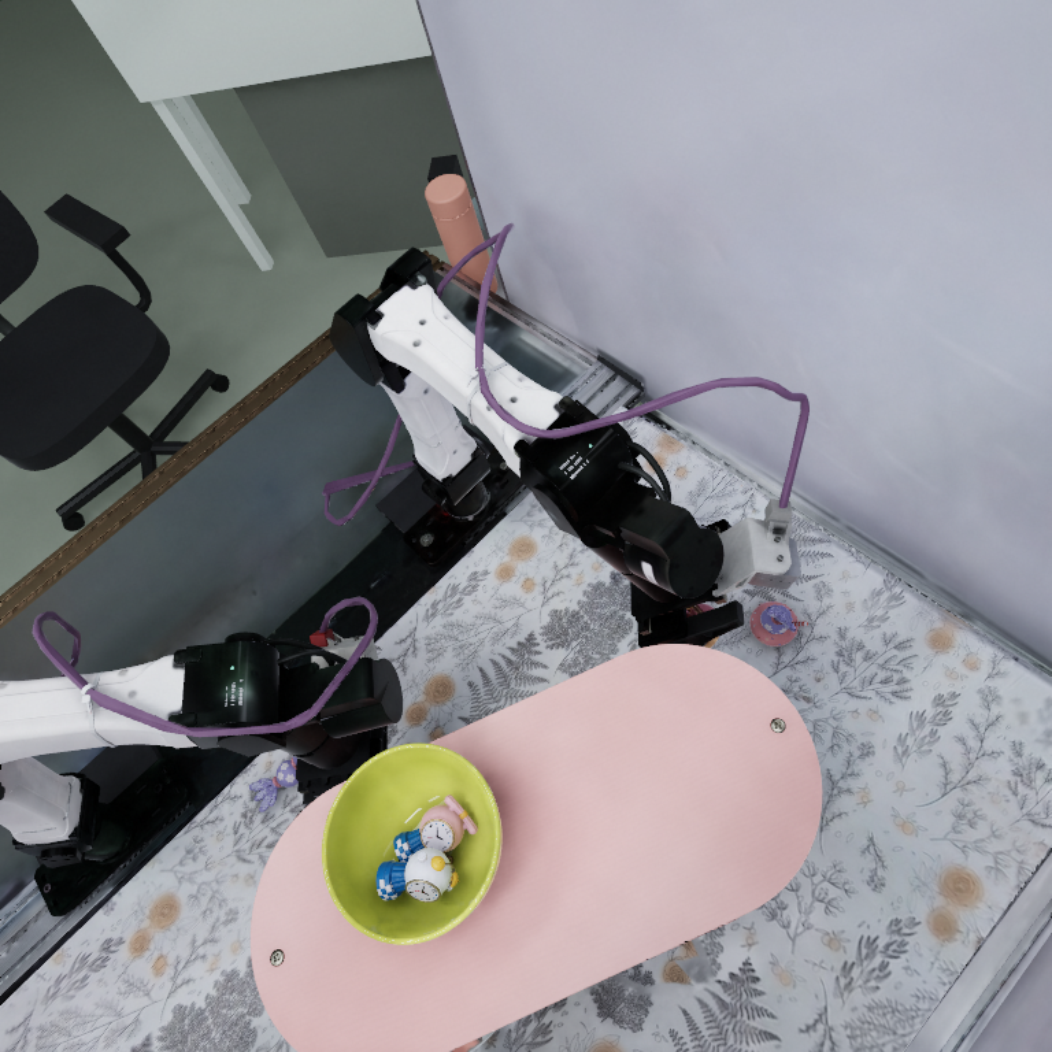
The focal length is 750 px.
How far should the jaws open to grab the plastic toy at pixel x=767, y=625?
Probably around 0.054 m.

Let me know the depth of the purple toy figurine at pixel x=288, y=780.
About 0.906 m.

